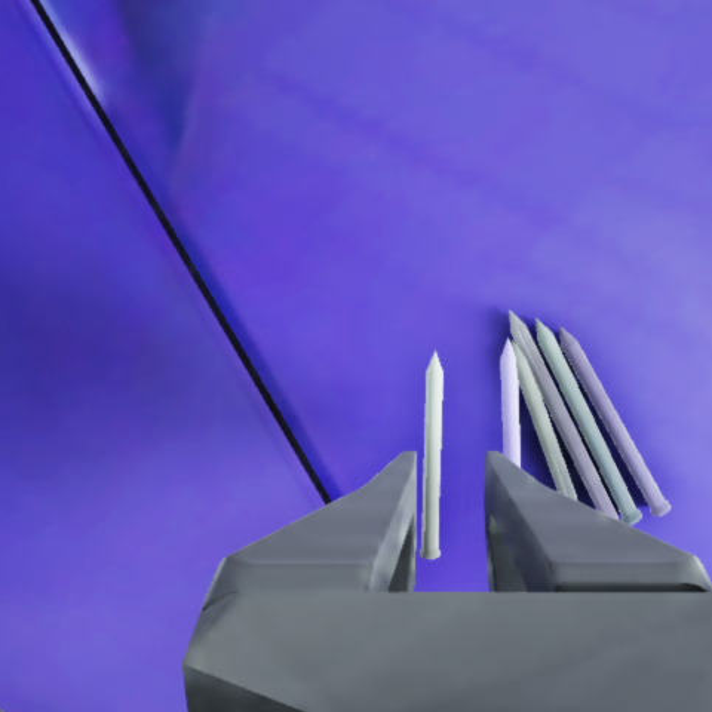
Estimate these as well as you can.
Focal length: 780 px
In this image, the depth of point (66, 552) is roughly 20.2cm.
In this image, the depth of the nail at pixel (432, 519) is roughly 18.6cm.
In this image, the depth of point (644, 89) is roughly 16.8cm.
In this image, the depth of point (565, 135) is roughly 17.1cm.
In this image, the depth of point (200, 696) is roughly 8.6cm.
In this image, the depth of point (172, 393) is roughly 19.2cm.
